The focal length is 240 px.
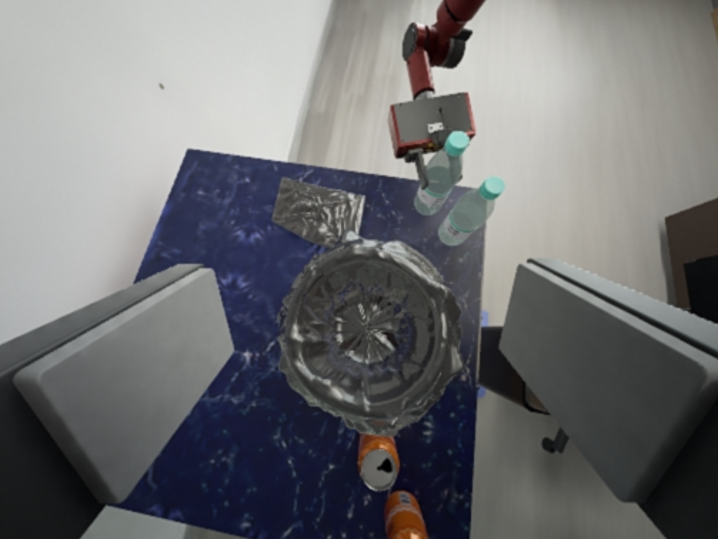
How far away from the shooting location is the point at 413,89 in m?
0.46

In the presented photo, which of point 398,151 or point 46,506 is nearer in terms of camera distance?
point 46,506

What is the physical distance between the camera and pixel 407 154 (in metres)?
0.46

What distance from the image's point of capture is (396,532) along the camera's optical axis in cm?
36.8

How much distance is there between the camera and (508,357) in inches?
2.55

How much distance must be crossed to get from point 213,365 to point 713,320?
398 millimetres

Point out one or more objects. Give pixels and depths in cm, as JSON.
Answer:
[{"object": "orange drink can", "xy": [376, 458], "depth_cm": 37.6}, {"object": "shiny grey bin bag", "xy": [420, 365], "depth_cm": 29.1}, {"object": "clear water bottle", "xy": [444, 171], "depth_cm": 41.1}]

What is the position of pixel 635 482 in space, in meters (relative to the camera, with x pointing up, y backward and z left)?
(-0.031, -0.035, -0.040)

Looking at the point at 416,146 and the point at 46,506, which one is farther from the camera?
the point at 416,146

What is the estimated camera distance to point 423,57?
450 mm

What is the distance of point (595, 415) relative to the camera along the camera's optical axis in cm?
4.0

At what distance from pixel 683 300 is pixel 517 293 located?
6.376 ft

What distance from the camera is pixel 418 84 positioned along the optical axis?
452 millimetres

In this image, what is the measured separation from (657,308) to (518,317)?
0.081ft

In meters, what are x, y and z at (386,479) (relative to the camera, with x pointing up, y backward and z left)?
(-0.322, -0.369, -0.042)

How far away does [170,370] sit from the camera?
4.8 centimetres

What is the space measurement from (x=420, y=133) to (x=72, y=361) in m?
0.52

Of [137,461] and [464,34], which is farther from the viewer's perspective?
[464,34]
